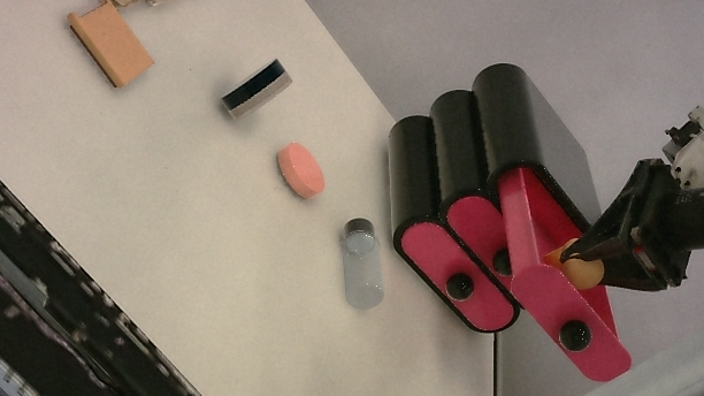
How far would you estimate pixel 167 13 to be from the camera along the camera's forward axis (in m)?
1.060

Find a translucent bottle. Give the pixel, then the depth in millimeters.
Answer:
[369, 288], 1063 millimeters

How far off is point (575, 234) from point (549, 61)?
0.923 ft

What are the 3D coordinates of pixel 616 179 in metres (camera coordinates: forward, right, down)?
(1.516, 0.349, -0.025)

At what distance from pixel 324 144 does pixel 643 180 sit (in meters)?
0.339

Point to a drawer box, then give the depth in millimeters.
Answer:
(475,207), 1194 millimeters

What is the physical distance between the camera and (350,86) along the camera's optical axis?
137.9 cm

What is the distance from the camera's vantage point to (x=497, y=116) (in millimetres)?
1231

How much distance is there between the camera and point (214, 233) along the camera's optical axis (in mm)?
932

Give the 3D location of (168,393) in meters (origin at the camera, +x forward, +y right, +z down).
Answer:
(0.766, -0.122, 0.129)

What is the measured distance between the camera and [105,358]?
72.9 centimetres

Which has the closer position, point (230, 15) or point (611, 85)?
point (230, 15)

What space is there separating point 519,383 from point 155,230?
69.5 centimetres

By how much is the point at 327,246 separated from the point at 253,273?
15.8cm

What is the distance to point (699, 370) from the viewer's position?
72.8cm

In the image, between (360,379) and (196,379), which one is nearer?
(196,379)

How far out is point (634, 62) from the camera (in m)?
1.434

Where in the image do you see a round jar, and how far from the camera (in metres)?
(236, 114), 1.044 metres

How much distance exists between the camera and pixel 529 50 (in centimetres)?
144.2

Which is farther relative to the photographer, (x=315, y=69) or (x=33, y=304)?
(x=315, y=69)
